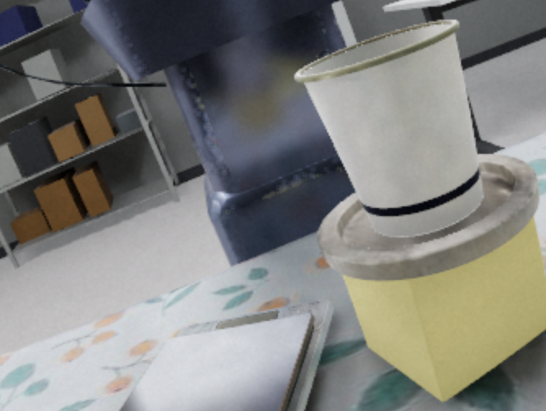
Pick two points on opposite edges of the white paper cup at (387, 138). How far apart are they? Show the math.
Actual size ≈ 5.7 cm
Opposite edges: (338, 154), (470, 114)
Apparent size = √((470 - 338)² + (154 - 114)²) = 138 px
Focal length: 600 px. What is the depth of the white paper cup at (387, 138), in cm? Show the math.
Depth = focal length × actual size / apparent size = 600 × 5.7 / 138 = 24.8 cm
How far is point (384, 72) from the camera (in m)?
0.22
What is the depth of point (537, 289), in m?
0.25
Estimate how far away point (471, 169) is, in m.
0.24
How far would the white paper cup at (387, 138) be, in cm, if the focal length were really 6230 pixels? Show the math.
Depth = focal length × actual size / apparent size = 6230 × 5.7 / 138 = 257.3 cm
